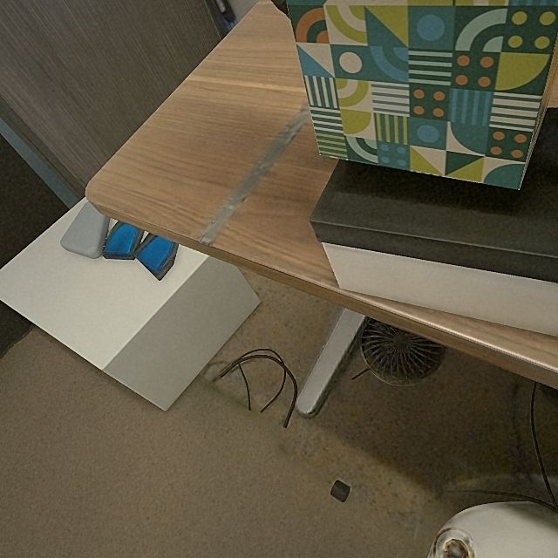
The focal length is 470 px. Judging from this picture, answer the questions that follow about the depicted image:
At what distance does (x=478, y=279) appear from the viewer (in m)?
0.277

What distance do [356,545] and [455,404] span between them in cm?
39.3

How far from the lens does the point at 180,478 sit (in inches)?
49.27

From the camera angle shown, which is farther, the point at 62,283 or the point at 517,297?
the point at 62,283

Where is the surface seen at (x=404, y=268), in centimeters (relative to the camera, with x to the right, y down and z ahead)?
(8.0, -0.7, 30.1)

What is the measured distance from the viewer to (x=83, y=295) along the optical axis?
1.305 metres

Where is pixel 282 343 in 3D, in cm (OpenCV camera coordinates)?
(0.9, 19.1, 137.8)

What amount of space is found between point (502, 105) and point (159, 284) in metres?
1.110

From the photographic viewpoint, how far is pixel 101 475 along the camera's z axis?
1332 mm

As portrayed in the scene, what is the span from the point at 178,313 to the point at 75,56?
3.499 feet

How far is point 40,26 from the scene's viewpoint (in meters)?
1.537

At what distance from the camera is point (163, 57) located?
193.6 centimetres

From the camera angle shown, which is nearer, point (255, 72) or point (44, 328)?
point (255, 72)

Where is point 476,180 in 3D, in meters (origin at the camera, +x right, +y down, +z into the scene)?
(0.102, -0.051, 0.243)

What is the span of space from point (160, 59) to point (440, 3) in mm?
1998

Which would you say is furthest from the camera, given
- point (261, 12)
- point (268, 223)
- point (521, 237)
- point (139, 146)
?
point (261, 12)

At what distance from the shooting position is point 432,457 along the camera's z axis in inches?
42.60

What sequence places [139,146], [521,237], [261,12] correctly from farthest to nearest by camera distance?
[261,12]
[139,146]
[521,237]

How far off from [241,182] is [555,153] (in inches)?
11.22

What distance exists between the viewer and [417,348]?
3.759 ft

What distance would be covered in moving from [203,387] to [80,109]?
1123mm

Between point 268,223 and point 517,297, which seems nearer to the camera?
point 517,297

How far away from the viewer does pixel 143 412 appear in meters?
1.402
